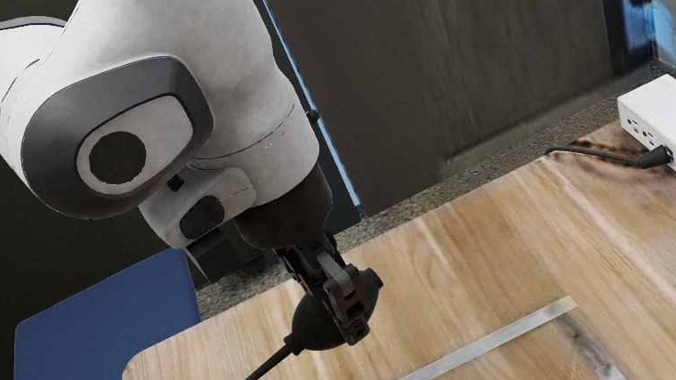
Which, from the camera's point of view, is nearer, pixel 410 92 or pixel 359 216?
pixel 410 92

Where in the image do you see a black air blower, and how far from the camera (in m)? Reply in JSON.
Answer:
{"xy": [312, 326], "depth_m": 0.648}

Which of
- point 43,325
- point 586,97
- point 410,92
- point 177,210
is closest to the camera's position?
point 177,210

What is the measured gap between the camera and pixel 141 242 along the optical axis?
88.60 inches

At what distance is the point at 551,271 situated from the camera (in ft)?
2.804

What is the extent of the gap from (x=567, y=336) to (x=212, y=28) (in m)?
0.492

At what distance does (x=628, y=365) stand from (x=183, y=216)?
0.447 m

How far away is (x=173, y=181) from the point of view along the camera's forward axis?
546 mm

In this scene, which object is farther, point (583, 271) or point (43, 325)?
point (43, 325)

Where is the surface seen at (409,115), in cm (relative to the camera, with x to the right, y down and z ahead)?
(19.8, -20.7, 224.6)

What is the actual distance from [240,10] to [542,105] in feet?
6.561

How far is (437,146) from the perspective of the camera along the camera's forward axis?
91.80 inches

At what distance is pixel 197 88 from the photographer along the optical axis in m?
0.479

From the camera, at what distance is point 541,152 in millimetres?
2350

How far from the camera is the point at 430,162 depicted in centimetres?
235.5

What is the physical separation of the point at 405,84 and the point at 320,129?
259 mm

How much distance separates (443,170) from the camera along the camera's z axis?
2.385 metres

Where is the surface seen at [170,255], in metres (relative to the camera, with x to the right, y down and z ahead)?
(-0.376, 0.148, 1.820)
